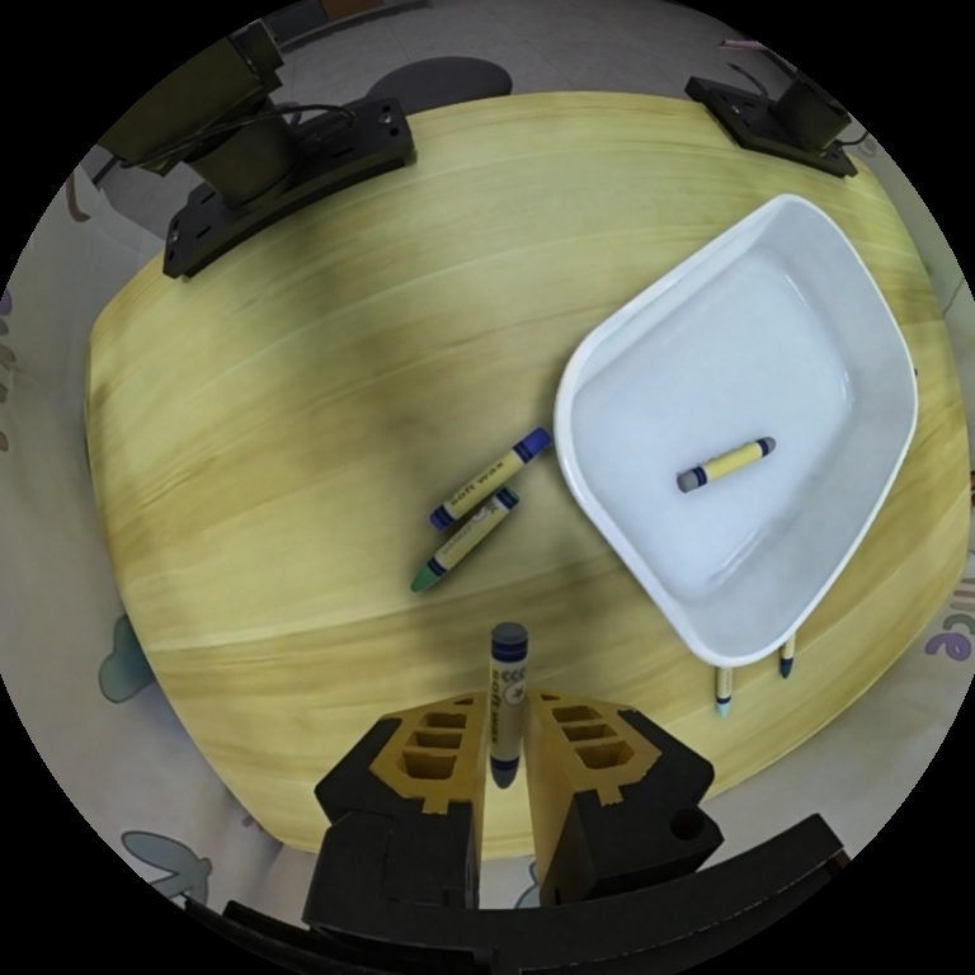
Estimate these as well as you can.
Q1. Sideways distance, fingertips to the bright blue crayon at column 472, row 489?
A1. left by 1.3cm

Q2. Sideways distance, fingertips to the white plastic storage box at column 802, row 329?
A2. right by 20.7cm

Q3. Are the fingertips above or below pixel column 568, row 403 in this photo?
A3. below

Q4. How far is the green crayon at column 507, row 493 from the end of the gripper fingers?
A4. approx. 9.5cm

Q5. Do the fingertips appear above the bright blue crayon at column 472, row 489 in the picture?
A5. no

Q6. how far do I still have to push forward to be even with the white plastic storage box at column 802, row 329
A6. approx. 8.2cm

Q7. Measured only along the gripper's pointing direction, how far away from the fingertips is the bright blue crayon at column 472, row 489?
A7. approx. 7.6cm

